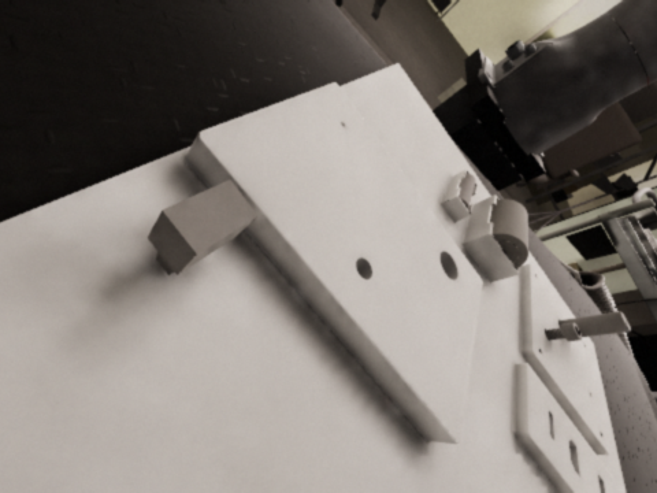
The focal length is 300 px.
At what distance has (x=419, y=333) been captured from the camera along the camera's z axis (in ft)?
0.426

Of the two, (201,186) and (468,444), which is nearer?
(201,186)

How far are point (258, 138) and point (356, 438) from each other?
0.372ft

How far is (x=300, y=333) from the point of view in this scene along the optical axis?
10.6cm

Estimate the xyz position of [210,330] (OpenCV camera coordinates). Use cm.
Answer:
(-3.5, 2.5, 8.6)

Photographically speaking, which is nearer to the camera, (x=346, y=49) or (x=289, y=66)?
(x=289, y=66)

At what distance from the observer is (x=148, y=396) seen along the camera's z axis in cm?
7.0

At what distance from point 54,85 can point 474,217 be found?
0.872ft

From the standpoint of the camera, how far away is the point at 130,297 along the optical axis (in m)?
0.075

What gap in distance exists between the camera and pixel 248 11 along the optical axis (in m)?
0.172

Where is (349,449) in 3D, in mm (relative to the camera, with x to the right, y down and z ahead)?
(7, 69, 102)

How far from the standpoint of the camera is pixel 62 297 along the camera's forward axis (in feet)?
0.216

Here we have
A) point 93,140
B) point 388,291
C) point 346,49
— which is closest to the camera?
point 93,140

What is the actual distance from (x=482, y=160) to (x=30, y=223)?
55.8 cm

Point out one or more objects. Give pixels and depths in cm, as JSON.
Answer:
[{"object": "grey peg", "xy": [604, 321], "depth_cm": 26.1}, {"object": "thick grey cylinder", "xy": [512, 215], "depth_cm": 23.5}, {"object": "small grey block", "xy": [192, 238], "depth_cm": 6.5}]

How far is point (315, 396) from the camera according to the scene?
101 mm

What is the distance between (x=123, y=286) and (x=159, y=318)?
0.040 ft

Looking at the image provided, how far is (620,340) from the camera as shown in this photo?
50.8 cm
